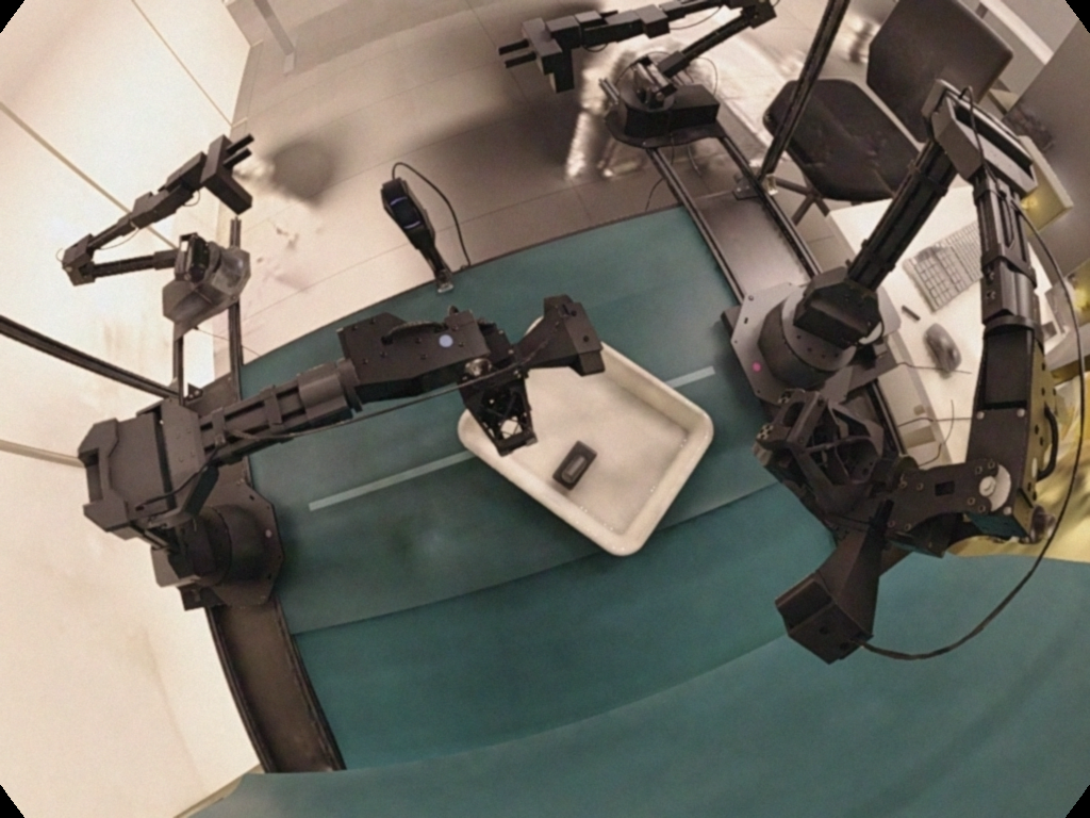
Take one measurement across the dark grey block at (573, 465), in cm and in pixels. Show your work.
Real size ~ 6.3 cm
Opposite edges: (561, 484), (588, 446)
Apparent size = sqrt((588 - 561)**2 + (484 - 446)**2) = 47 px
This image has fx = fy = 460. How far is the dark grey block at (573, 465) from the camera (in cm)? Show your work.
Distance from the camera = focal length * real size / apparent size = 460 * 6.3 / 47 = 61.7 cm
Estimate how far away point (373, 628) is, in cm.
59.4
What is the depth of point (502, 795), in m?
0.396
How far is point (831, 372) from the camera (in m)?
0.522
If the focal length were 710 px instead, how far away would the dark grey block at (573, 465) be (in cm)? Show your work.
Distance from the camera = focal length * real size / apparent size = 710 * 6.3 / 47 = 95.2 cm
